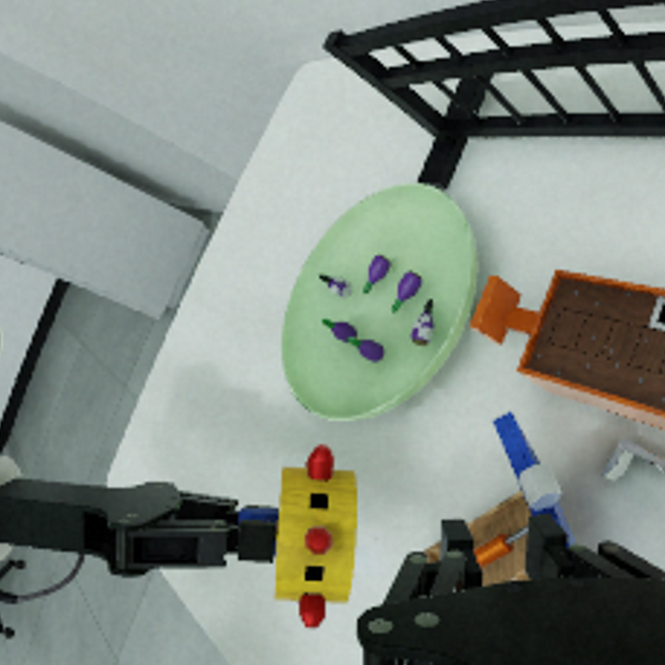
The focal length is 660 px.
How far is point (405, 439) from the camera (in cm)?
46.1
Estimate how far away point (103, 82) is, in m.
1.265
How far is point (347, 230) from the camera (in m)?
0.558
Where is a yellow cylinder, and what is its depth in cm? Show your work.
Location: (294, 570)
Edges: (297, 467), (297, 600)
Size in the image = 600 - 467 = 133 px
Real size ≈ 6.4 cm
Depth = focal length * real size / size in the image = 660 * 6.4 / 133 = 31.8 cm
